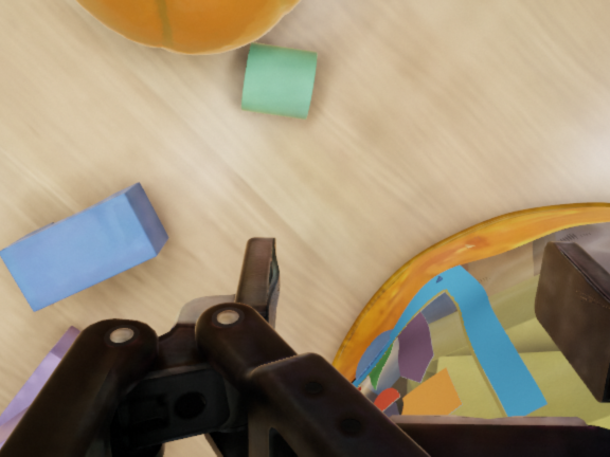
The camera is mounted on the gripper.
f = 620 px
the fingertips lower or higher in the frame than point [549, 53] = lower
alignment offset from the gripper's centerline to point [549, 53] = right 11.2 centimeters, up 3.0 centimeters
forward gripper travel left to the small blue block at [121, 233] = 14.6 centimeters
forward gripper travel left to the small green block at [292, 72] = 18.0 centimeters
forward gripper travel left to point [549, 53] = 20.2 centimeters
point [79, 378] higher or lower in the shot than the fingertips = lower
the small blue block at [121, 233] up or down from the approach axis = down
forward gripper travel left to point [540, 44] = 20.3 centimeters
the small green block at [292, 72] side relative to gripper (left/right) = left
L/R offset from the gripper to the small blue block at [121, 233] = left 11.7 centimeters
